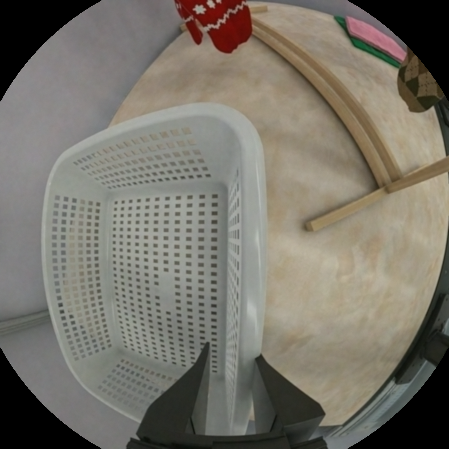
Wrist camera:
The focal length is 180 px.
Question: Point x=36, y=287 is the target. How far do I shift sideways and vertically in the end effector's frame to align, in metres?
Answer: 0.414 m to the left / 0.038 m down

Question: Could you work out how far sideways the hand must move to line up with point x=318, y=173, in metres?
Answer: 0.114 m to the right

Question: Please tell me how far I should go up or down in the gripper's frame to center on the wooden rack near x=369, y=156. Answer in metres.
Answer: 0.187 m up

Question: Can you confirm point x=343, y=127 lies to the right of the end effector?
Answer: yes

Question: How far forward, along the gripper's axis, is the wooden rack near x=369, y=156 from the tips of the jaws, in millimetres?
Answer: approximately 42 mm

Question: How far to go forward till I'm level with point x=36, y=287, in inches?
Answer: approximately 3.9 in

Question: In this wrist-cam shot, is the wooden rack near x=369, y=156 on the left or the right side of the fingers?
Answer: right

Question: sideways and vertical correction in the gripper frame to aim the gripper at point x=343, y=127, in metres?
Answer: 0.170 m to the right / 0.240 m up

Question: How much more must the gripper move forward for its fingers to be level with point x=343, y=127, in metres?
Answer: approximately 0.062 m

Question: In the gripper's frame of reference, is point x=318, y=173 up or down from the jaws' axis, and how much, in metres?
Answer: 0.163 m up

